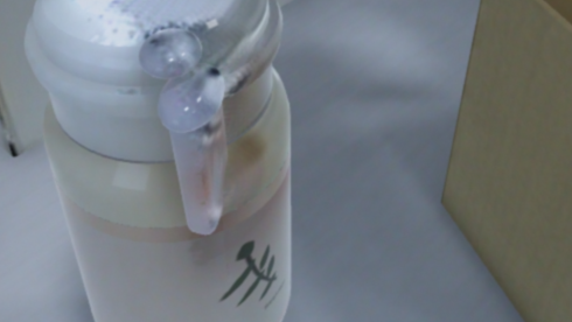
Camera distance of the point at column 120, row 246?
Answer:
Approx. 21.4 centimeters.
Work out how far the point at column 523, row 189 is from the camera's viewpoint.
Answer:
Approx. 29.1 centimeters.
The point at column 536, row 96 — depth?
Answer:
Approx. 26.9 centimeters.
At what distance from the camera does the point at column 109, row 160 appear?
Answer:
Approx. 19.8 centimeters.
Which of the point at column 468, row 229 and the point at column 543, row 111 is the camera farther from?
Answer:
The point at column 468, row 229.
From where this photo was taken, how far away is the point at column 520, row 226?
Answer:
Approx. 30.0 centimeters.
